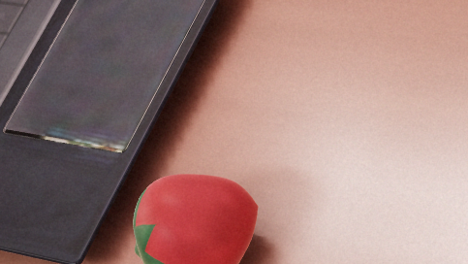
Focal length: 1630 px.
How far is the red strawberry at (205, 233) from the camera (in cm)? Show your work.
Physical size: about 5.2 cm
Edges: (132, 222), (249, 241)
Size in the image = sqrt((249 - 132)^2 + (241 - 222)^2) = 119 px
Distance from the camera = focal length * physical size / size in the image = 1630 * 5.2 / 119 = 71.2 cm
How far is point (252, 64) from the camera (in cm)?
80.3
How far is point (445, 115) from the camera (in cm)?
74.2
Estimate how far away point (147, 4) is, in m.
0.826
